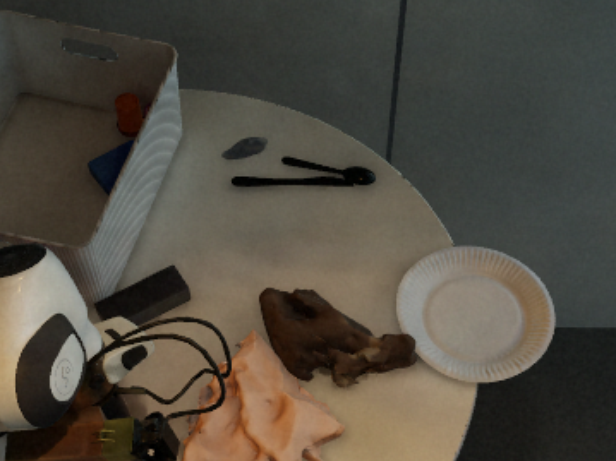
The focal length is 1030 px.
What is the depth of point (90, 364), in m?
1.013
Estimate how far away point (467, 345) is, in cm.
146.0
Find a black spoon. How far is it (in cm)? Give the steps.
Position in the image: (354, 177)
Edges: (288, 165), (375, 178)
Apparent size = √((375 − 288)² + (178 − 165)²) = 88 px
Real size ≈ 13.7 cm
Distance from the camera = focal length × real size ÷ apparent size = 1030 × 13.7 ÷ 88 = 160.4 cm
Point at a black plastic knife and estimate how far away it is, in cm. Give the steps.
Position in the image: (320, 180)
Edges: (231, 181), (346, 181)
Apparent size = 346 − 231 = 115 px
Real size ≈ 17.6 cm
Distance from the camera = focal length × real size ÷ apparent size = 1030 × 17.6 ÷ 115 = 157.6 cm
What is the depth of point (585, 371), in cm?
273.2
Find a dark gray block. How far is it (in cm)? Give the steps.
Position in the image: (150, 302)
Edges: (134, 282), (152, 318)
Apparent size = √((152 − 134)² + (318 − 282)²) = 40 px
Real size ≈ 5.6 cm
Distance from the camera = focal length × real size ÷ apparent size = 1030 × 5.6 ÷ 40 = 144.2 cm
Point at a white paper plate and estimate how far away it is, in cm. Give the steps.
Position in the image: (462, 309)
Edges: (396, 314), (553, 314)
Apparent size = 553 − 396 = 157 px
Real size ≈ 22.6 cm
Distance from the camera = focal length × real size ÷ apparent size = 1030 × 22.6 ÷ 157 = 148.3 cm
